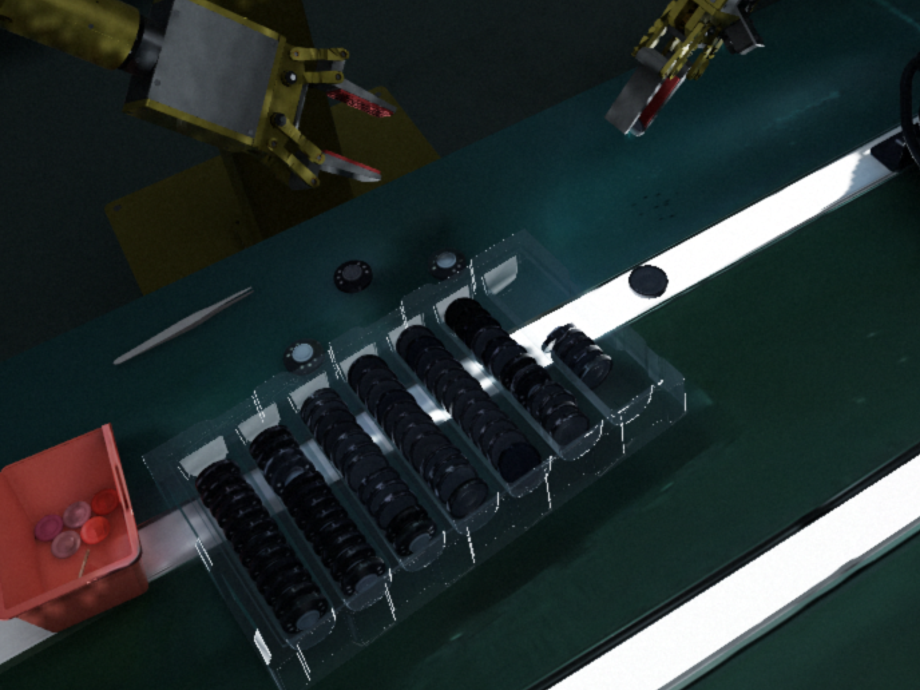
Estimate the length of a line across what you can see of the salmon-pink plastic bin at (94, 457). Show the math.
Physical size ≈ 14.1 cm
Opposite edges: (38, 452), (80, 621)
Size in pixels = sqrt((80 - 38)^2 + (621 - 452)^2) = 174 px
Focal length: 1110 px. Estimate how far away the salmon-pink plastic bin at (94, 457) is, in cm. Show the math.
Distance from the camera = focal length * physical size / size in pixels = 1110 * 14.1 / 174 = 89.9 cm
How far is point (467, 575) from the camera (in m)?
0.841
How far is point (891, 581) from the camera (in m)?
0.816
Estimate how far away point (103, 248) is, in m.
2.097
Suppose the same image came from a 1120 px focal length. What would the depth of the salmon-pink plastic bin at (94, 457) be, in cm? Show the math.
Distance from the camera = focal length * physical size / size in pixels = 1120 * 14.1 / 174 = 90.8 cm
